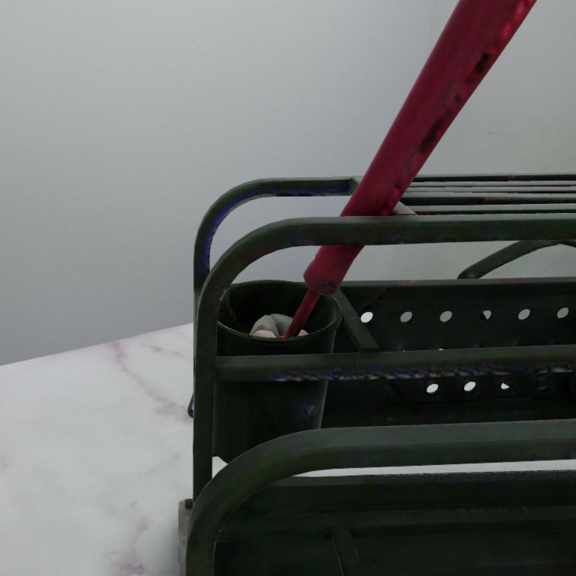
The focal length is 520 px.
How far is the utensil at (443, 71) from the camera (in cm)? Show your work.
True span ≈ 2.1 cm
Opposite edges: (426, 61), (474, 90)
Span in pixels = √((474 - 426)² + (90 - 61)²) = 56 px
Depth = focal length × true span / span in pixels = 520 × 2.1 / 56 = 19.5 cm
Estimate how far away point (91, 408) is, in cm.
51.8
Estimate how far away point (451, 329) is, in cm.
34.0
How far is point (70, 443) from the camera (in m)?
0.470
